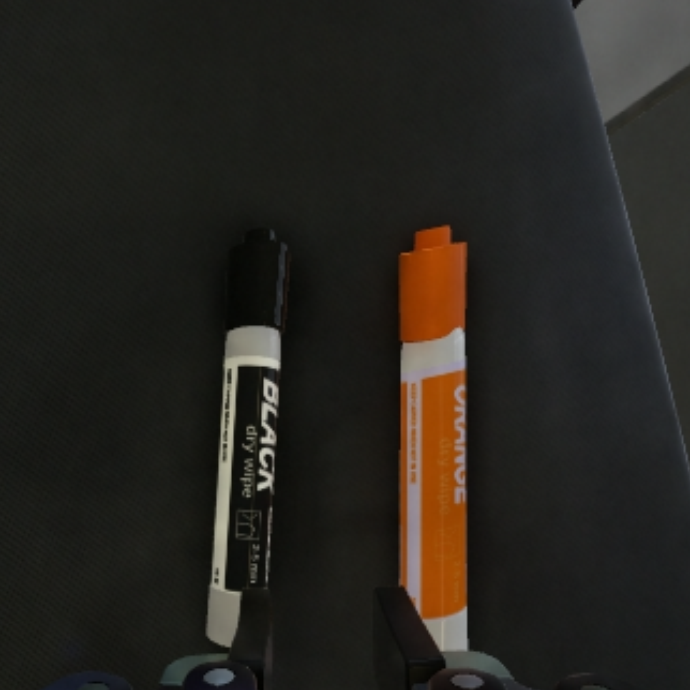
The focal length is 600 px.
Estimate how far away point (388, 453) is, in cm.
18.8
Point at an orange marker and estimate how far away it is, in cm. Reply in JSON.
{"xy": [425, 442], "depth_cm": 17.4}
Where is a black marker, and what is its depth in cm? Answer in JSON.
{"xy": [258, 423], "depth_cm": 16.9}
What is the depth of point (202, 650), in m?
0.19
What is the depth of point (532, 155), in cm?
18.3
